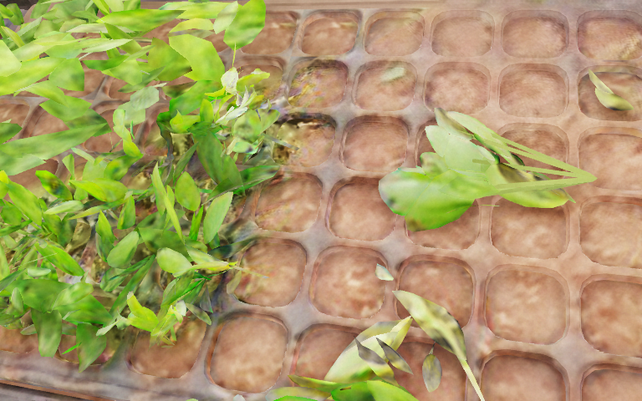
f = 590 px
**Question:** The green cutting at 405,185 is less than 20 cm from camera, true?
**Answer:** no

**Question:** Need to know the nearer one: the spot at 211,36 or the yellowish leaf scrap at 611,99. Reply in plain English.
**Answer:** Between the spot at 211,36 and the yellowish leaf scrap at 611,99, the one more in the foreground is the yellowish leaf scrap at 611,99.

**Question:** Give me the range from the camera to the long thin leaf at 421,308. Reply in plain English.
**Answer:** The long thin leaf at 421,308 appears at a camera distance of 28.0 cm.

**Question:** Of the spot at 589,365 and the spot at 341,246, which is a longer way from the camera? Reply in plain English.
**Answer:** From the camera's viewpoint, the farther of the spot at 589,365 and the spot at 341,246 is the spot at 341,246.

**Question:** Depth reading at the spot at 287,140? Reply in plain English.
**Answer:** The z-distance from the camera to the spot at 287,140 is 35.3 cm.

**Question:** Let me know the depth of the spot at 312,75. Reply in plain English.
**Answer:** In camera coordinates, the spot at 312,75 has a depth of 37.6 cm.

**Question:** What distance is the spot at 394,63 from the camera at? Reply in plain English.
**Answer:** In camera coordinates, the spot at 394,63 has a depth of 36.7 cm.

